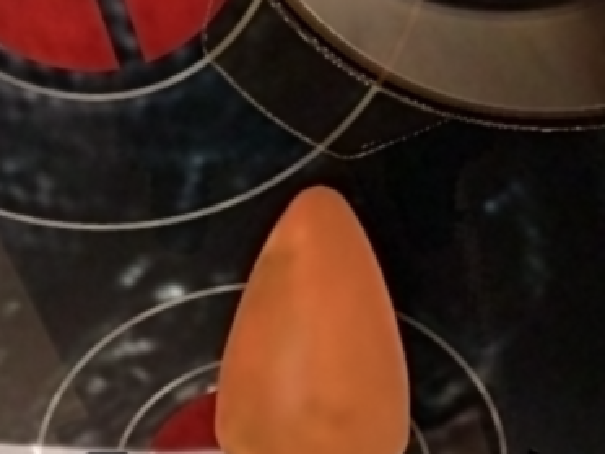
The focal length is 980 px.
In this picture, how far from the camera is the orange toy vegetable near [342, 384]? I need it in cm. 14.9
From the camera, how far is the point at [264, 134]? I need it in cm. 16.0
Depth of the point at [602, 331] from the viewer? I need it in cm. 17.9
At what distance from the camera does the point at [462, 280] appear? I need it in cm. 17.4
What's the spatial distance between the point at [602, 331] and the orange toy vegetable near [342, 384]? I need it in cm. 5.7
